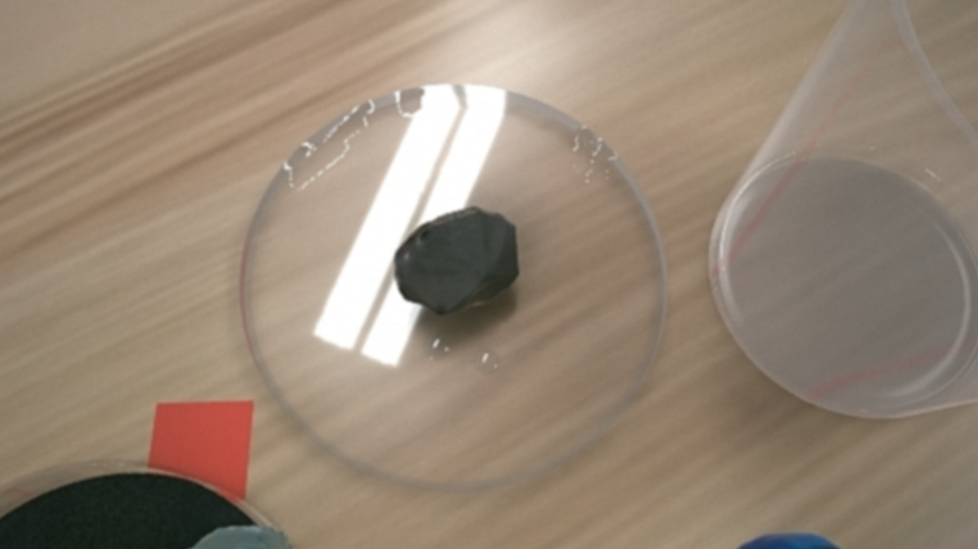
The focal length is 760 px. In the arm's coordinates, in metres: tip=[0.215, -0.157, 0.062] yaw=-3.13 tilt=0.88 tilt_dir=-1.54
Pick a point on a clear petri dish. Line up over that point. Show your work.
Clear petri dish: pixel (559, 371)
Spot straight below the gripper: (497, 546)
Gap right in the picture ~ 0.013 m
Gap up in the picture ~ 0.035 m
Picture right, in the arm's axes = (cos(yaw), sin(yaw)) = (cos(-3.13), sin(-3.13)) = (-1.000, -0.012)
Picture up, in the arm's axes = (-sin(yaw), cos(yaw)) = (0.012, -1.000)
Move = gap right * picture right + gap up * picture up = 0.013 * (-1.000, -0.012) + 0.035 * (0.012, -1.000) = (-0.013, -0.035) m
Target = tip + move = (0.215, -0.157) + (-0.013, -0.035) = (0.202, -0.192) m
Length of the move = sqrt((-0.013)**2 + (-0.035)**2) = 0.037 m
Lined up before the move (within 0.02 m)? 0.037 >= 0.02, so no
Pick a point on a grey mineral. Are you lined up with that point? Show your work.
Grey mineral: pixel (446, 274)
Spot straight below the gripper: (497, 546)
Gap right in the picture ~ -0.009 m
Gap up in the picture ~ 0.051 m
Picture right, in the arm's axes = (cos(yaw), sin(yaw)) = (cos(-3.13), sin(-3.13)) = (-1.000, -0.012)
Picture up, in the arm's axes = (-sin(yaw), cos(yaw)) = (0.012, -1.000)
Move = gap right * picture right + gap up * picture up = -0.009 * (-1.000, -0.012) + 0.051 * (0.012, -1.000) = (0.010, -0.051) m
Target = tip + move = (0.215, -0.157) + (0.010, -0.051) = (0.225, -0.208) m
Length of the move = sqrt(0.010**2 + (-0.051)**2) = 0.052 m
Lined up (within 0.02 m)? 0.052 >= 0.02, so no
